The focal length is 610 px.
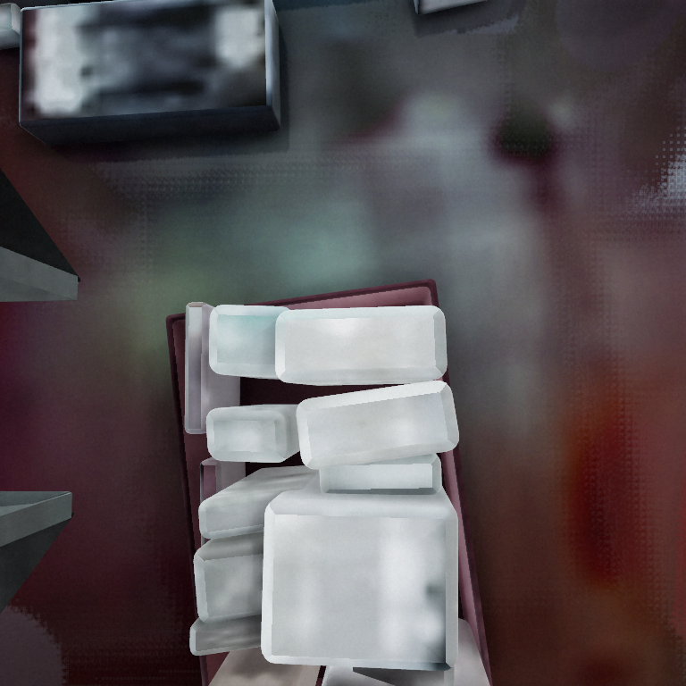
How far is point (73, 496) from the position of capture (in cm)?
25.7

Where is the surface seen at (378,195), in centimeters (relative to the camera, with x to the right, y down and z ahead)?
(1.5, -6.2, 25.6)

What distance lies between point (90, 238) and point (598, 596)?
253 millimetres

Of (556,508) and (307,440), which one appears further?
(556,508)

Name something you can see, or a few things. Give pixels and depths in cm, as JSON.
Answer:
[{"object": "white packet", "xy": [357, 606], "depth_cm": 16.0}, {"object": "rectangular case", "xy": [117, 43], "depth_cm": 24.7}]

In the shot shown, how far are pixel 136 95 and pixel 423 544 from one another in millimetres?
202

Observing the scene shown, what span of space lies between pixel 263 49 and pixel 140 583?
220 millimetres

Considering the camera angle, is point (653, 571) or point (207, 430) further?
point (653, 571)

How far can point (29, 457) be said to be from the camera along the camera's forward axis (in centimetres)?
25.9

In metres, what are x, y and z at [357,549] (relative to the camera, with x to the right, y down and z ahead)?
(0.004, 0.054, 0.162)

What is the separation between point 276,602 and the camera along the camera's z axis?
6.36 inches

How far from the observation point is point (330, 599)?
16.1 cm

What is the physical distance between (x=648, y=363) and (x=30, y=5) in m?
0.307

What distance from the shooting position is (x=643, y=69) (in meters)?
0.252

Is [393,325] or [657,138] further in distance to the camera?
[657,138]

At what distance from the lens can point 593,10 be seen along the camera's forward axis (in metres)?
0.255

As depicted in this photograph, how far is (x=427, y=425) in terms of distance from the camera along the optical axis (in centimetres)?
17.2

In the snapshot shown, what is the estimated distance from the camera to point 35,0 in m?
0.276
